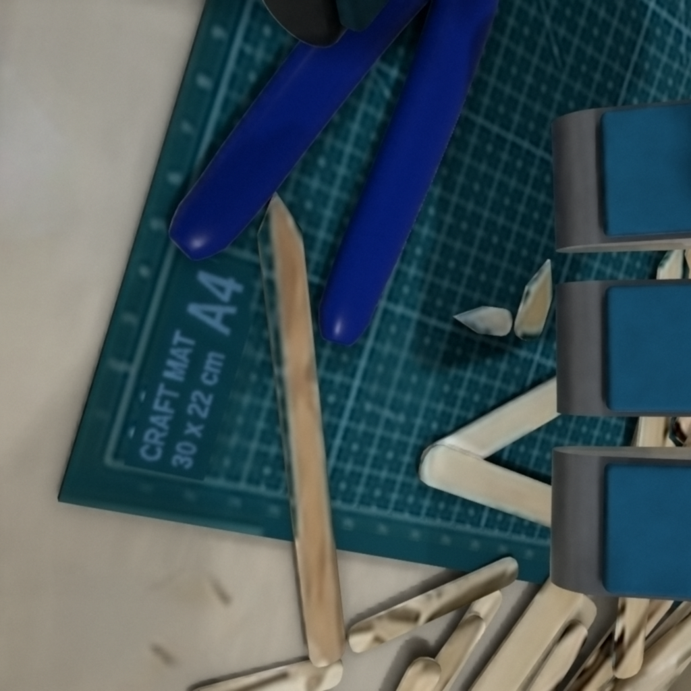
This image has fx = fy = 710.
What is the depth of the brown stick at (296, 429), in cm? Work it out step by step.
True size ≈ 1.0 cm
Endpoints: (280, 431), (322, 426)
Size in the image = √((322 - 280)² + (431 - 426)²) = 42 px
Distance from the camera = focal length · true size / size in the image = 710 · 1.0 / 42 = 16.9 cm
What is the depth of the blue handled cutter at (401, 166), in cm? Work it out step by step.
True size ≈ 1.4 cm
Endpoints: (375, 156), (433, 178)
Size in the image = √((433 - 375)² + (178 - 156)²) = 62 px
Distance from the camera = focal length · true size / size in the image = 710 · 1.4 / 62 = 16.0 cm
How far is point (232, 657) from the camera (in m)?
0.169
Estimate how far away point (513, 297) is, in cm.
18.5
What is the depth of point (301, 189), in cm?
15.5
